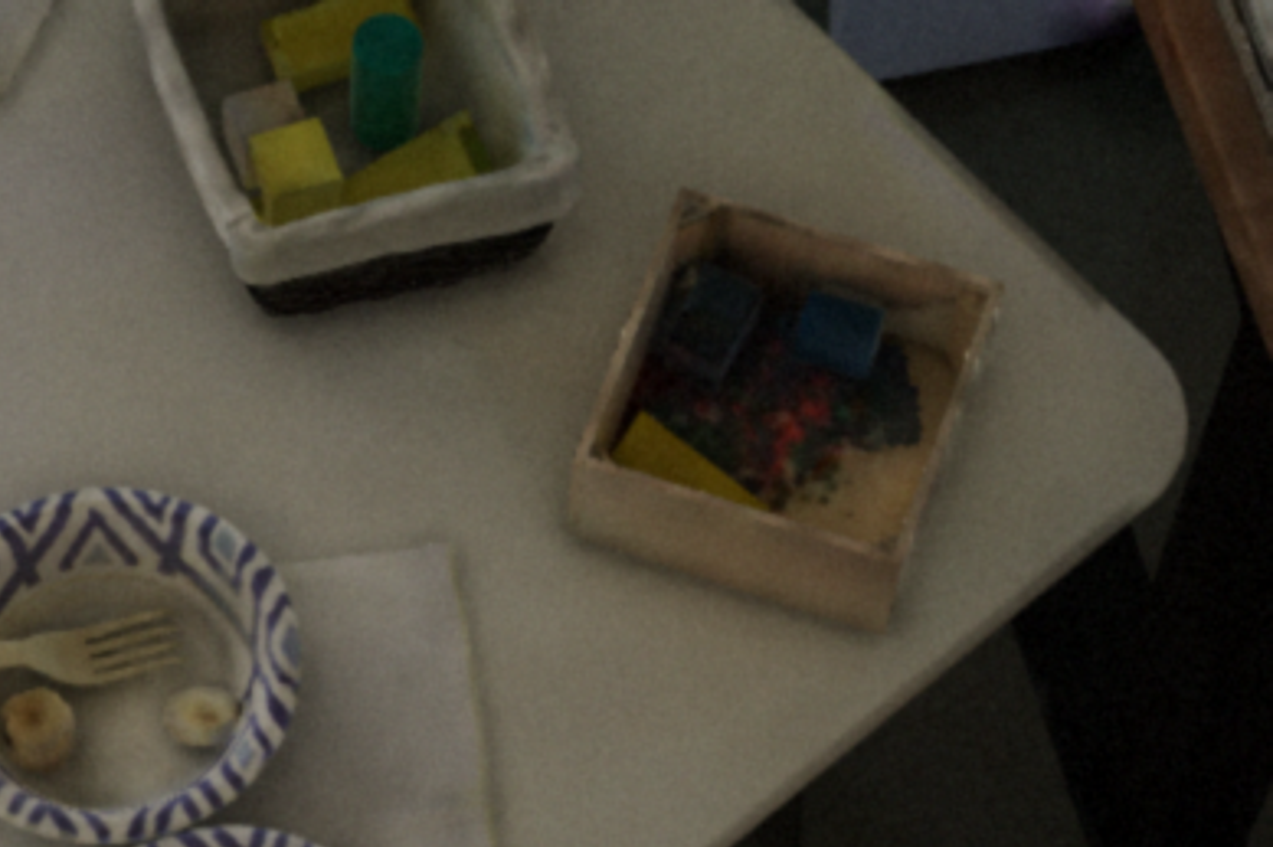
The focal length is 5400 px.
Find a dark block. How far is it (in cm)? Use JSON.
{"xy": [718, 331], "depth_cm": 212.1}
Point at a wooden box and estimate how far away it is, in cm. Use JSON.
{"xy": [832, 554], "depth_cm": 206.4}
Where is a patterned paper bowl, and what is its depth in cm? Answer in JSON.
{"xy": [181, 570], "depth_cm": 210.4}
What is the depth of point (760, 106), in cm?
220.9
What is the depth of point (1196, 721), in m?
2.540
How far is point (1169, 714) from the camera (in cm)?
258.3
